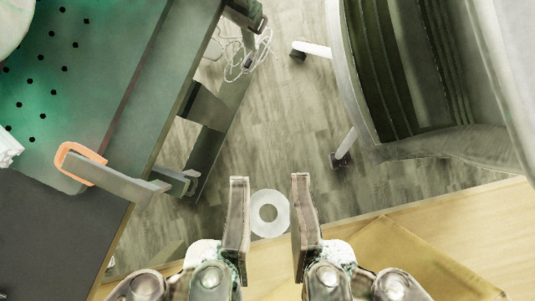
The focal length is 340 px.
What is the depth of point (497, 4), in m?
0.155
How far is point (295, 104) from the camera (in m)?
1.195
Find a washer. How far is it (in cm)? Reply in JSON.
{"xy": [266, 194], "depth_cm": 14.4}
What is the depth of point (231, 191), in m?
0.124
